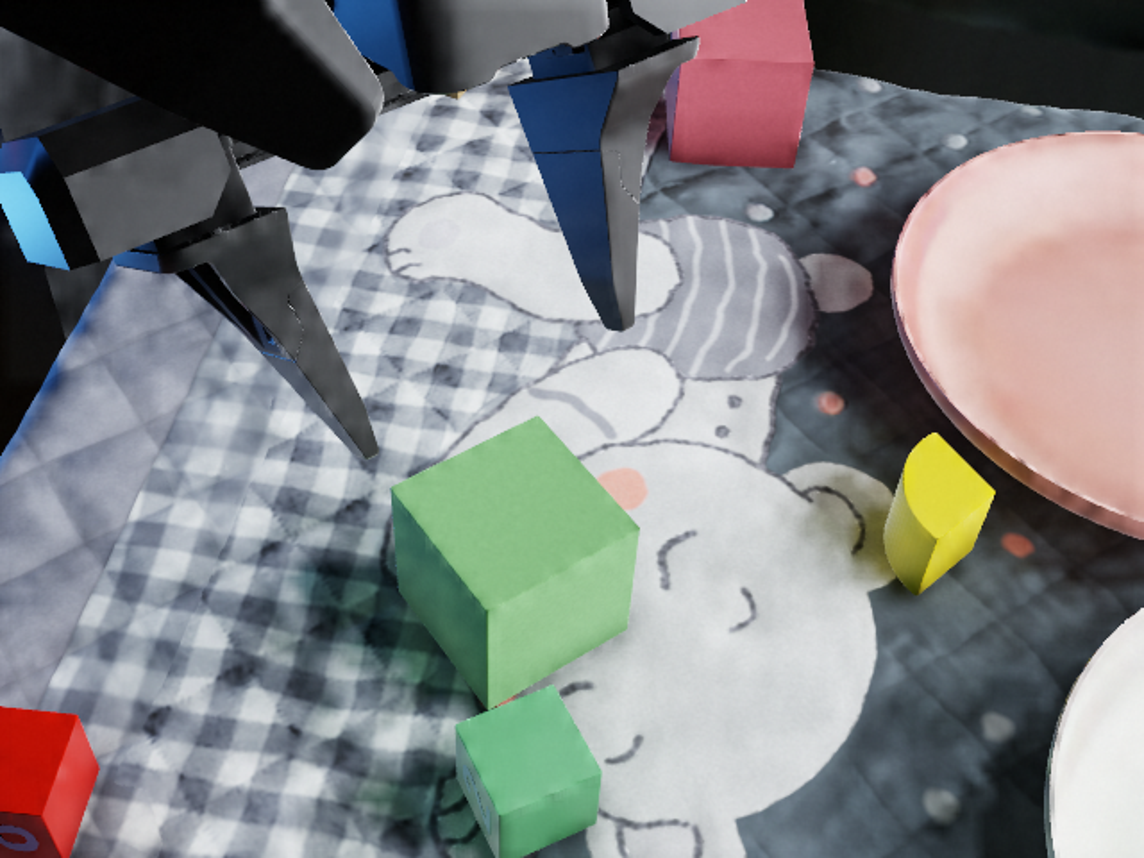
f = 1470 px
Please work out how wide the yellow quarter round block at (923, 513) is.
around 37 mm
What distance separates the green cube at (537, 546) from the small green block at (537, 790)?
around 64 mm
